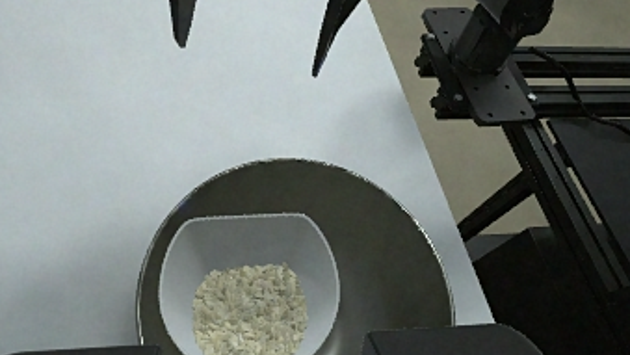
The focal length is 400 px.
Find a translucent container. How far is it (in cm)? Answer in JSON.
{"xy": [264, 283], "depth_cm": 20.3}
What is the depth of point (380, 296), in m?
0.343
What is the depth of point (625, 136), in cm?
50.7
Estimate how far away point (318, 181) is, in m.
0.342
